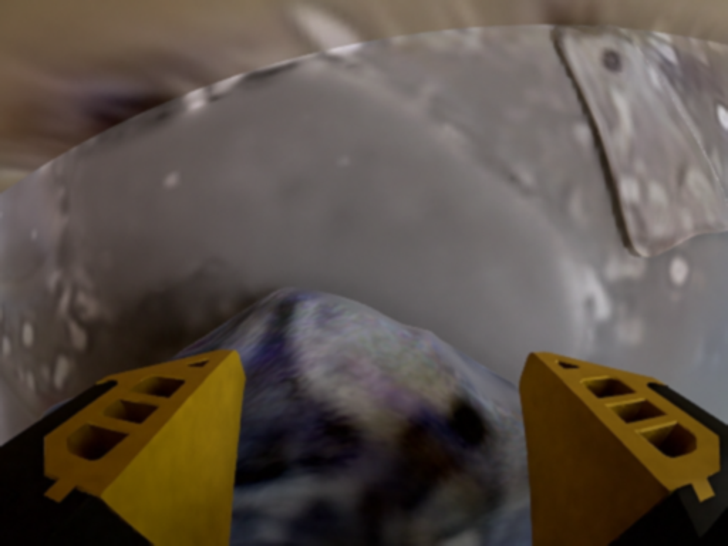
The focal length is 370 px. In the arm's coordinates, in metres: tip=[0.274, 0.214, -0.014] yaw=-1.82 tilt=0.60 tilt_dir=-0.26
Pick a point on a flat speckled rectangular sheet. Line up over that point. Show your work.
Flat speckled rectangular sheet: at (671, 181)
Where the gripper would land: (383, 356)
Error right in the picture ≈ 0.165 m
Error up in the picture ≈ 0.081 m
Picture right, in the arm's axes = (cos(yaw), sin(yaw)) = (cos(-1.82), sin(-1.82)) = (-0.247, -0.969)
Picture up, in the arm's axes = (-sin(yaw), cos(yaw)) = (0.969, -0.247)
Move = error right × picture right + error up × picture up = 0.165 × (-0.247, -0.969) + 0.081 × (0.969, -0.247) = (0.038, -0.180) m
New position = tip + move = (0.274, 0.214) + (0.038, -0.180) = (0.312, 0.034) m
Distance to move = √(0.038² + (-0.180)²) = 0.184 m
Lined up before the move (within 0.02 m)? 0.184 ≥ 0.02, so no
